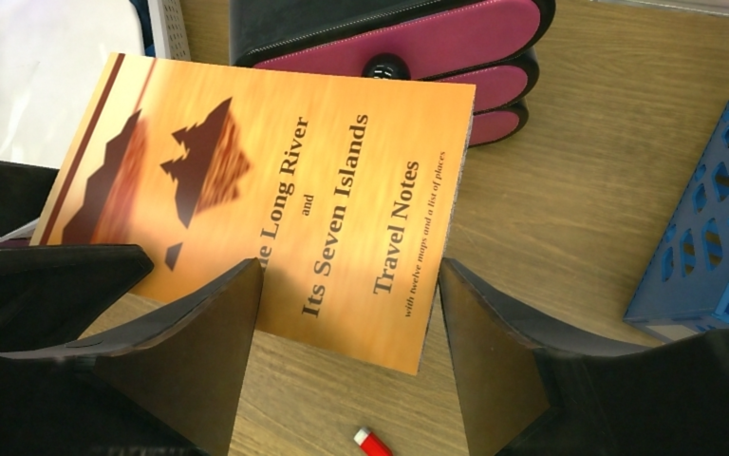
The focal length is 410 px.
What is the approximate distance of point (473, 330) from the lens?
4.22 inches

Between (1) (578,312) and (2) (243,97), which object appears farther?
(1) (578,312)

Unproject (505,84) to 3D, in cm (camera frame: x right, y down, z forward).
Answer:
(9.8, -9.9, 28.4)

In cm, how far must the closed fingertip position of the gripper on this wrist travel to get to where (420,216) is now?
2.9

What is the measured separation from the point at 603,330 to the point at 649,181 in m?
0.128

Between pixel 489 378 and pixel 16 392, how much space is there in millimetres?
86

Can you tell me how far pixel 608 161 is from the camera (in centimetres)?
34.8

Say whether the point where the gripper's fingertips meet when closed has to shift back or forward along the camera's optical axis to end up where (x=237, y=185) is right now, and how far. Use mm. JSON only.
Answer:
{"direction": "forward", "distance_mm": 24}

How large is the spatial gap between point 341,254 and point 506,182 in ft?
0.843

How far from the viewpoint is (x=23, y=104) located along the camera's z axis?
402 mm

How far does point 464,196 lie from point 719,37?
0.251m

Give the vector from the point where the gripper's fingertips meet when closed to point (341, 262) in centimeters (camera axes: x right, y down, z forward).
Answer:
(-0.3, 0.4, 0.7)

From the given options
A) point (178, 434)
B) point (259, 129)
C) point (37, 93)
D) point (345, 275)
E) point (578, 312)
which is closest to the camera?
point (178, 434)

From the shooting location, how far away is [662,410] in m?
0.043

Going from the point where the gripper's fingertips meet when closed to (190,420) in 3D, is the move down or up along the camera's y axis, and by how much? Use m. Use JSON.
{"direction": "down", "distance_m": 0.035}

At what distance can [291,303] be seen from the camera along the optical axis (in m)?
0.153

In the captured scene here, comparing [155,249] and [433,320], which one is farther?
[433,320]

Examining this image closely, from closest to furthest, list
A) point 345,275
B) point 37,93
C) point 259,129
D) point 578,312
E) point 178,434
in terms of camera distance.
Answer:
1. point 178,434
2. point 345,275
3. point 259,129
4. point 578,312
5. point 37,93

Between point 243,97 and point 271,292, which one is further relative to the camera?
point 243,97

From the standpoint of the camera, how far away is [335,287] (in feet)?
0.496

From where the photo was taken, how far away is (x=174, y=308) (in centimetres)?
9.9

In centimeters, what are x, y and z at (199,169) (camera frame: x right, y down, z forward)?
(-7.0, -2.5, 17.5)

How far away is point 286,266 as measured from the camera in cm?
15.7

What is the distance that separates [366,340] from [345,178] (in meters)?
0.061

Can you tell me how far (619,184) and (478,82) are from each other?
16.1 cm

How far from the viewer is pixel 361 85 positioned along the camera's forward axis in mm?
165

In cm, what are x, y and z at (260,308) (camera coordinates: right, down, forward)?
(-3.9, 3.0, 15.4)
